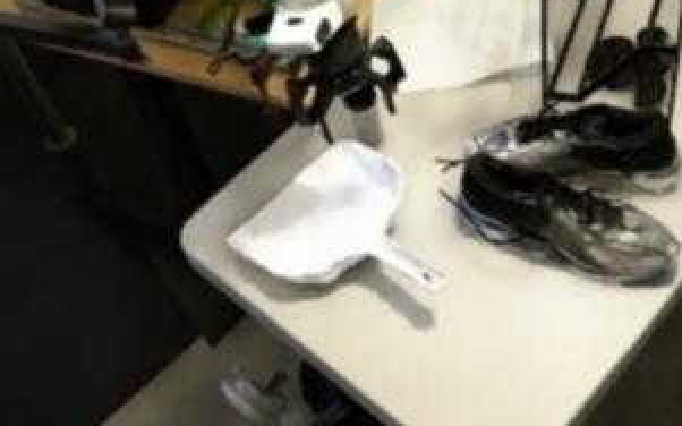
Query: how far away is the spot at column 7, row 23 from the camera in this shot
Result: Roughly 3.9 feet.
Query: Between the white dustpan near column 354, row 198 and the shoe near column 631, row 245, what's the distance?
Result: Roughly 1.3 feet.
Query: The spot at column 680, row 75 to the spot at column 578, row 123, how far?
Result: Roughly 0.8 feet.
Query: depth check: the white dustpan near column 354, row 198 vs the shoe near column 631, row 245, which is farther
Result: The white dustpan.
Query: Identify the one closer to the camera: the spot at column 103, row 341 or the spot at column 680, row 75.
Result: The spot at column 680, row 75.
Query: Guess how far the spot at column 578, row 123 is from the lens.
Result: Roughly 4.1 feet.
